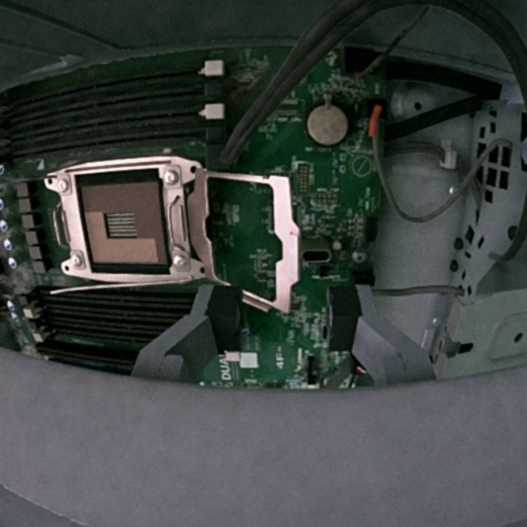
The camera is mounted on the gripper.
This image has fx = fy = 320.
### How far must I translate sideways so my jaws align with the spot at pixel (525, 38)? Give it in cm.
9.1cm to the right.

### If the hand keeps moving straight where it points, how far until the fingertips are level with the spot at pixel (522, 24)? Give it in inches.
0.5in.

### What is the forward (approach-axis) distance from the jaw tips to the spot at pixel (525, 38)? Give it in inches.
1.0in.

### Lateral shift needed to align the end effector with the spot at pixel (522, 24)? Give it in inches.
3.2in to the right.

